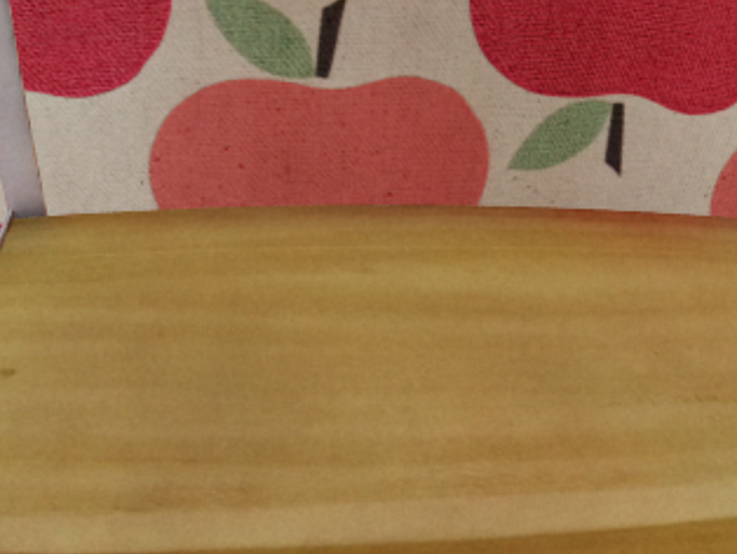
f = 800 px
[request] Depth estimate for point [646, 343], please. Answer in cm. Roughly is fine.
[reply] around 19 cm
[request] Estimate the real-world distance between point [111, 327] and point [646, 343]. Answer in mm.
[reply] around 129 mm
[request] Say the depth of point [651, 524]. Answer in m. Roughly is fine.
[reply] around 0.14 m
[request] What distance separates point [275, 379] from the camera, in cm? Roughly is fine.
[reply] around 17 cm
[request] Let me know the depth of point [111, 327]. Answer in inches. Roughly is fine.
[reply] around 7 in
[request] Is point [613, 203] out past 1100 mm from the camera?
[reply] no
